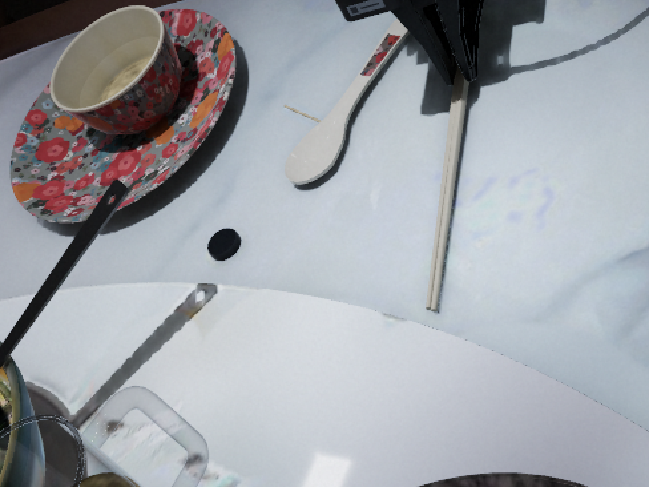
What's the distance to the white spoon near (307,164) from the camera position? [mm] Number only.
Answer: 1023
the depth at the beige chopsticks near (464,95)? [mm] Number only.
Answer: 978
What's the distance from my viewpoint to pixel (240,297)? [mm] Number only.
Answer: 936
In this picture, how far from the camera is the red floral bowl near (117,49)? [mm] Number only.
Answer: 1168
Depth of pixel (399,462) from the viewer? [mm] Number only.
Answer: 796
Could you tell me how far apart the white spoon near (307,164) and the red floral bowl near (117,49) really are? [mm] Number only.
Answer: 235
How far away from the viewer does pixel (536,374) sit? [mm] Number only.
Answer: 786
